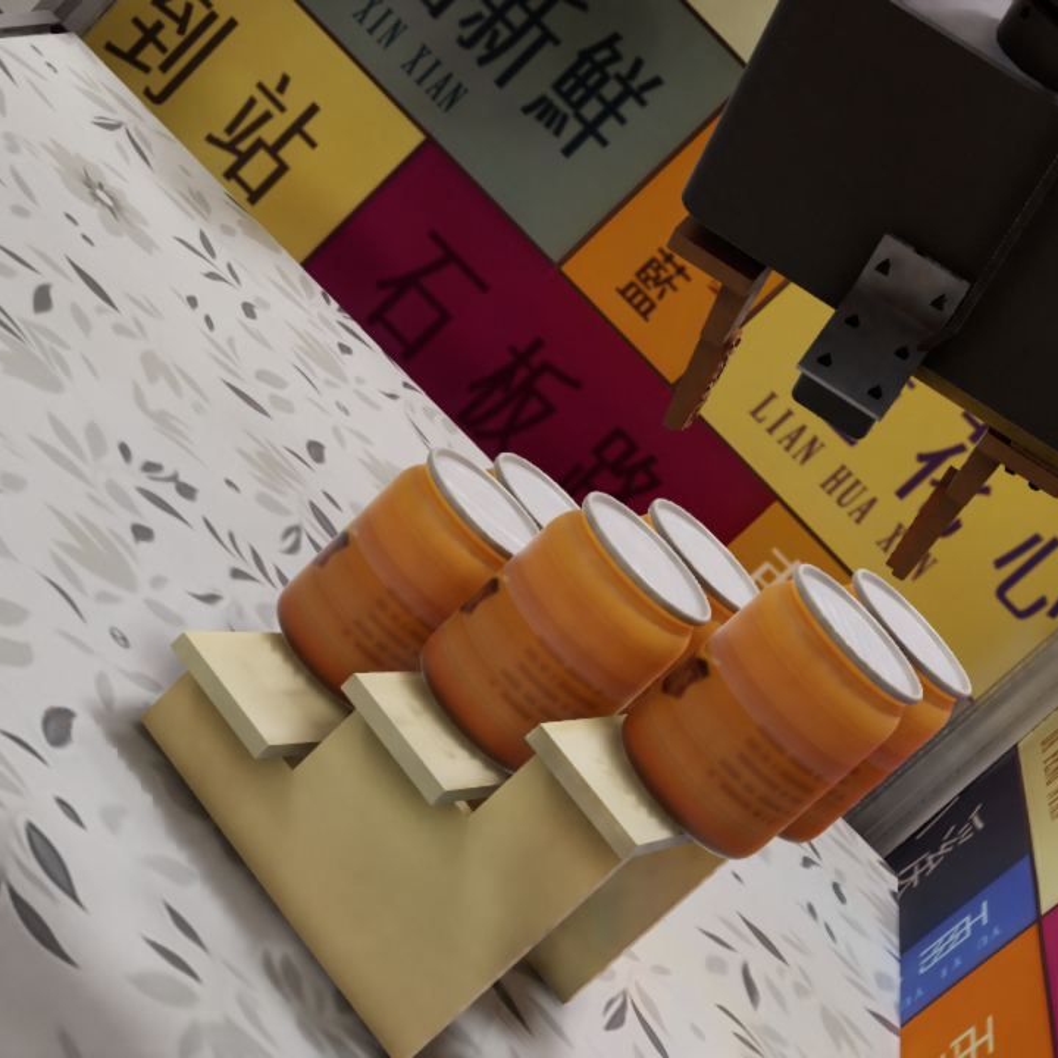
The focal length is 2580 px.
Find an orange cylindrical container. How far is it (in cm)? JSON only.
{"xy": [714, 716], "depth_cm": 86.0}
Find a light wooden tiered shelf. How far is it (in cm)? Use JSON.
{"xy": [431, 914], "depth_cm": 87.6}
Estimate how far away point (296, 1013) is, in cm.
85.5
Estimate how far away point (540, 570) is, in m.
0.889
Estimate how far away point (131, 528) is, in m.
1.040
